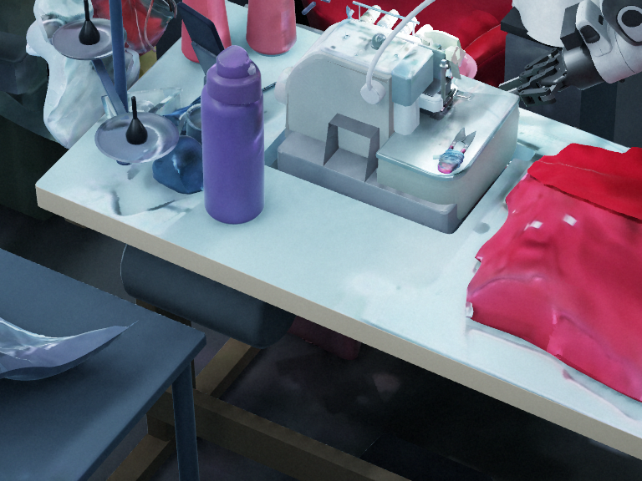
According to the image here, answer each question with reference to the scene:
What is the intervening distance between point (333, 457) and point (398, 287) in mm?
502

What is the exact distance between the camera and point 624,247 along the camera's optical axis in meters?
4.09

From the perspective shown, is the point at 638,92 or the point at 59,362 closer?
the point at 59,362

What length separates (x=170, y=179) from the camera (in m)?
4.23

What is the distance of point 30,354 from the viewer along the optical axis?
4.05m

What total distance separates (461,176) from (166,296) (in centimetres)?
51.7

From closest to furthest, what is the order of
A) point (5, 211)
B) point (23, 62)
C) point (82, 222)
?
point (82, 222) < point (23, 62) < point (5, 211)

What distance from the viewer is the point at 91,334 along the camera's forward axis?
13.468ft

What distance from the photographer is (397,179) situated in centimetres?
419.5

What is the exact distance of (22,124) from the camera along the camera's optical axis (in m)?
5.09

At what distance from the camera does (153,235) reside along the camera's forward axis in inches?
164.83

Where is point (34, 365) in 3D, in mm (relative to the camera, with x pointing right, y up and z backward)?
(-411, -179, -4010)

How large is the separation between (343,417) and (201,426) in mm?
376

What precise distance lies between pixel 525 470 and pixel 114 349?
93.7cm

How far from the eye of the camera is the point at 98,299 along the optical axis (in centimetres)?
427.2

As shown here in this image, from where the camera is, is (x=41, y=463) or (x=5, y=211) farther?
(x=5, y=211)

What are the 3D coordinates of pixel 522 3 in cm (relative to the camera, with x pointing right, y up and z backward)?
(32.5, 38.4, -451.9)
